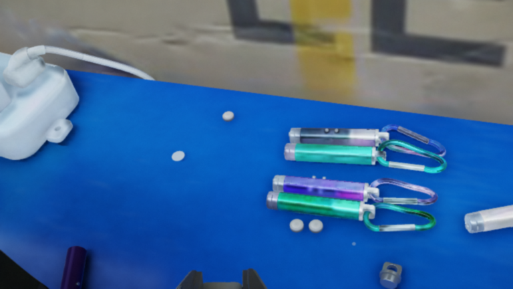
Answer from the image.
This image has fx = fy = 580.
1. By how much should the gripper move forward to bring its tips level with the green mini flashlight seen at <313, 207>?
Approx. 164 mm.
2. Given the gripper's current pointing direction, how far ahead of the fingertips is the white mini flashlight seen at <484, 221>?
Approx. 138 mm.
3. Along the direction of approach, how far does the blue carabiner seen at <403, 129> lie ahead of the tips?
Approx. 227 mm.
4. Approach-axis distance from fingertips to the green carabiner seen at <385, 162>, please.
Approx. 200 mm.
